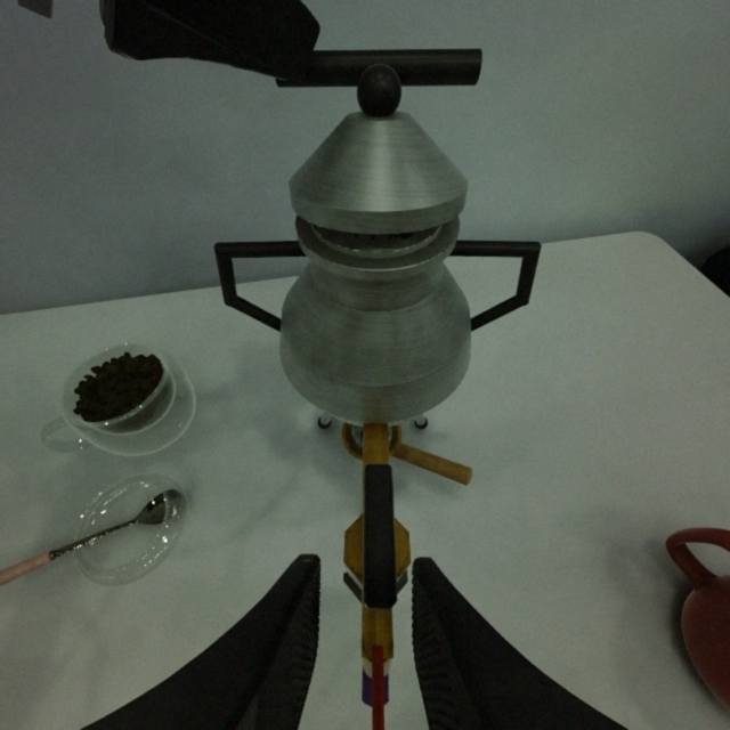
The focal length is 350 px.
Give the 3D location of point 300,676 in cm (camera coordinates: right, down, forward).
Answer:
(-1.4, 6.8, 7.7)

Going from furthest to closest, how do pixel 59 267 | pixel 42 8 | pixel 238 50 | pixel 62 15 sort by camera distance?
pixel 59 267
pixel 62 15
pixel 238 50
pixel 42 8

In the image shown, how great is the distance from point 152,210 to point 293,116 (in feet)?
0.644

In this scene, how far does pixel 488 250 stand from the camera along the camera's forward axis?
6.11 inches

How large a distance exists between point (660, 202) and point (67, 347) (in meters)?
0.860

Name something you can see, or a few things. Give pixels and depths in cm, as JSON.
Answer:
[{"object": "clear coffee cup", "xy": [173, 405], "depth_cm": 31.3}, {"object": "pink spoon", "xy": [22, 568], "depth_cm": 25.6}, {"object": "wooden-handled container", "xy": [396, 446], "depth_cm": 30.7}, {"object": "golden fitting", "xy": [370, 548], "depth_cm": 10.6}, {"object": "silver metal pot", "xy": [340, 326], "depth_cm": 15.3}]

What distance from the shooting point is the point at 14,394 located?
1.289 feet

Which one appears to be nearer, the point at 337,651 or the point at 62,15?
the point at 337,651

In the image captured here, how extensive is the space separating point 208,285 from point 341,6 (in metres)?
0.350

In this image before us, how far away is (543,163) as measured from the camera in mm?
457

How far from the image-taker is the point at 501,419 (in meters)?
0.368

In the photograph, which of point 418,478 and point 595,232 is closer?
point 418,478

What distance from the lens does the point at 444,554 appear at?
0.967 ft

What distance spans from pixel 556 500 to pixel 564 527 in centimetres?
2.3

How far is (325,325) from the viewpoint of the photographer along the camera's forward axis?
0.512ft

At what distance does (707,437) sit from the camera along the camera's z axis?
1.162ft

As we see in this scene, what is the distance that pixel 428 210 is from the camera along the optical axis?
0.375ft

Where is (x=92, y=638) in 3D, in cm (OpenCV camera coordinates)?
(-20.4, 20.5, 26.4)
